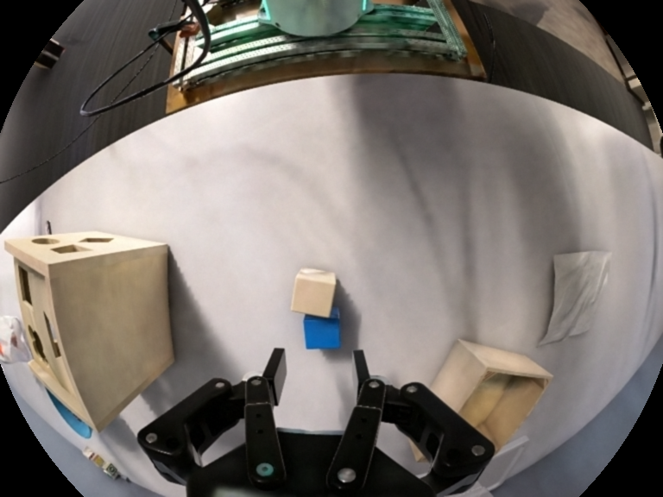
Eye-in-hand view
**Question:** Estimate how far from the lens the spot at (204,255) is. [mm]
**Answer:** About 212 mm.

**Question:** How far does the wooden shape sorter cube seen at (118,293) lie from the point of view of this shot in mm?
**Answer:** Around 139 mm.

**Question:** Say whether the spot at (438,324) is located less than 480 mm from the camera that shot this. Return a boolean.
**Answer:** True

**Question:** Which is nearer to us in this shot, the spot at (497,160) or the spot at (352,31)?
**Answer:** Should be the spot at (497,160).

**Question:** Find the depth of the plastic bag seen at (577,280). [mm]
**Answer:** The depth is 211 mm.

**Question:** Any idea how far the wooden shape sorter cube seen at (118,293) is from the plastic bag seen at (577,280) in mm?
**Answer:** Close to 523 mm.

